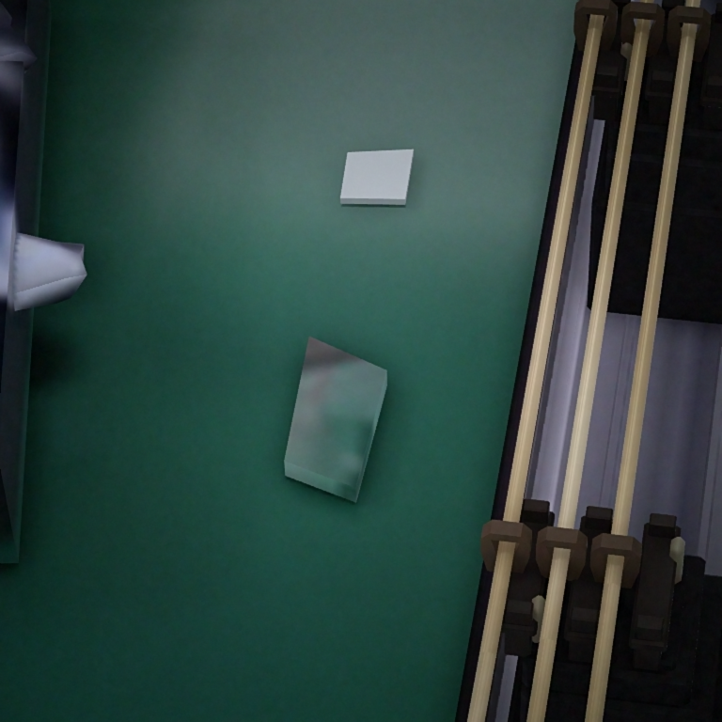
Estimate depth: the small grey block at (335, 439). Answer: 58.5 cm
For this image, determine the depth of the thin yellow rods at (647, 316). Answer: 51.7 cm
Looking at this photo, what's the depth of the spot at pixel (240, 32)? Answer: 67.6 cm
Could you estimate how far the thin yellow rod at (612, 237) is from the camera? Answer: 53.0 cm
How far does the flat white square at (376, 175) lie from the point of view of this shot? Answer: 64.0 cm
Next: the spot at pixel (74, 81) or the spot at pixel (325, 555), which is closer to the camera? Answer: The spot at pixel (325, 555)
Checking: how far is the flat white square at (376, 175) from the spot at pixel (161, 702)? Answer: 14.7 cm
